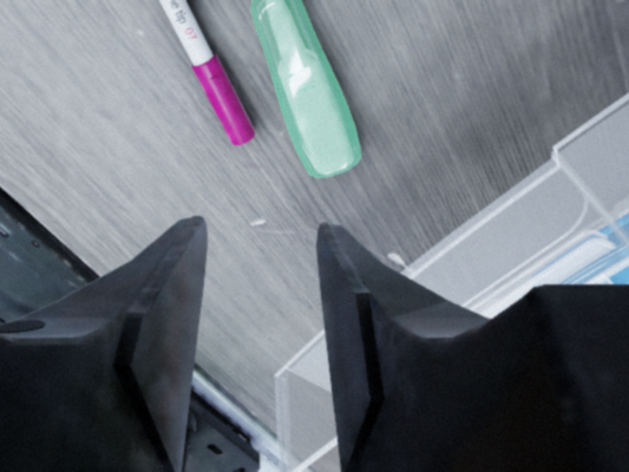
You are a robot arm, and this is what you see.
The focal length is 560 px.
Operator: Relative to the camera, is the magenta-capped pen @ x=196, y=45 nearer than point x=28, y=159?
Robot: yep
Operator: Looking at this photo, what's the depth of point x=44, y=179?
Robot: 27.1 cm
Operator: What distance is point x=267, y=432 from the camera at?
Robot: 42.8 cm
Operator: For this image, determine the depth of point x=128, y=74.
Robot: 24.2 cm
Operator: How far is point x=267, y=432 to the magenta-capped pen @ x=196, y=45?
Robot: 30.5 cm
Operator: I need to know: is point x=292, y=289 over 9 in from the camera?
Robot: yep
